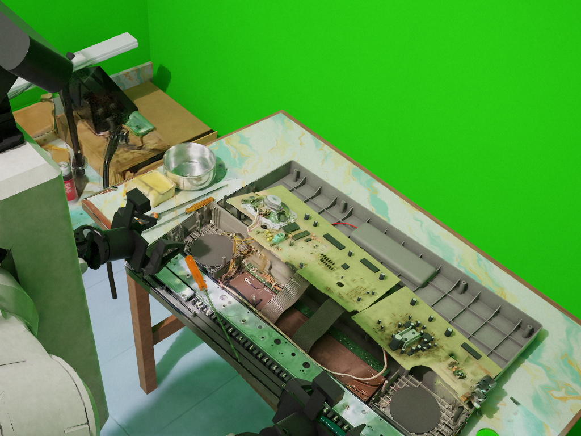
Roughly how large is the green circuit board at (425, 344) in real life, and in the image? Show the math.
Actual span ≈ 26.4 cm
Edge pixels: (376, 302), (487, 397)
Apparent span = √((487 − 376)² + (397 − 302)²) = 146 px
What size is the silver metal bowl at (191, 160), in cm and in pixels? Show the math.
Actual span ≈ 12.3 cm
Edge pixels: (163, 166), (216, 166)
Apparent span = 216 − 163 = 53 px
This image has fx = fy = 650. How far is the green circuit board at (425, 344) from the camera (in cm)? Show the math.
Distance from the camera = focal length × actual span / apparent span = 650 × 26.4 / 146 = 117.5 cm
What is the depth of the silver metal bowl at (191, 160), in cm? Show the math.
Distance from the camera = focal length × actual span / apparent span = 650 × 12.3 / 53 = 150.8 cm
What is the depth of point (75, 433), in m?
0.48
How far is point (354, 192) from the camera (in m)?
1.60
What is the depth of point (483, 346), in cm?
129.4
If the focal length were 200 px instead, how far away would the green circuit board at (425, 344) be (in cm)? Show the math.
Distance from the camera = focal length × actual span / apparent span = 200 × 26.4 / 146 = 36.2 cm
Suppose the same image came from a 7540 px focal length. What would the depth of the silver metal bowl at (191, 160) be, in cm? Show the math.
Distance from the camera = focal length × actual span / apparent span = 7540 × 12.3 / 53 = 1749.8 cm
